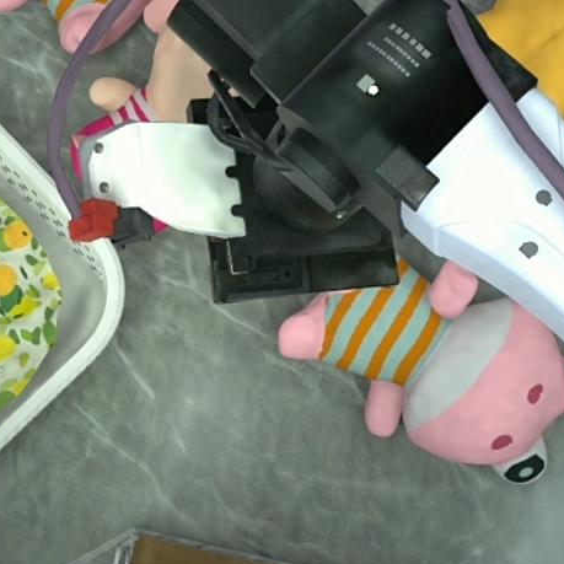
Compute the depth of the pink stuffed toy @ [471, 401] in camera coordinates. The depth of the pink stuffed toy @ [471, 401] is 74.9 cm.
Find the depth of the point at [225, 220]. The camera sees the point at [225, 220] at a depth of 58.4 cm.
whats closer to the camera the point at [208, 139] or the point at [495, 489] Of the point at [208, 139] and the point at [495, 489], nearest the camera position is the point at [208, 139].
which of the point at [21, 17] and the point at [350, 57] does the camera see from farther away Of the point at [21, 17] and the point at [350, 57], the more distant from the viewpoint is the point at [21, 17].
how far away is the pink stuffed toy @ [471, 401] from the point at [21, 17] Measured point to point, the point at [21, 17] and the pink stuffed toy @ [471, 401] are 43.7 cm apart.
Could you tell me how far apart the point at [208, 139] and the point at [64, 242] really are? The straight-line distance between the point at [208, 139] and the point at [64, 242] is 29.1 cm.
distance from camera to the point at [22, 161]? Seen from the camera, the point at [22, 161] lies at a depth of 77.4 cm.
